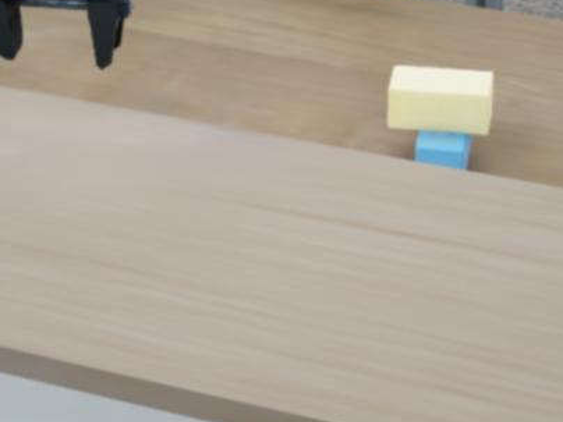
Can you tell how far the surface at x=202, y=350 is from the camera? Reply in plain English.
The surface at x=202, y=350 sits about 78.8 centimetres away.
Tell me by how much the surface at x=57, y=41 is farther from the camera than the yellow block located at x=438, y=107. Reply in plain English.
17.9 centimetres.
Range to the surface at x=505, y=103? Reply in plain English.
I'd estimate 121.0 centimetres.
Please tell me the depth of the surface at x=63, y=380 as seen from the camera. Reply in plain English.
79.2 centimetres from the camera.
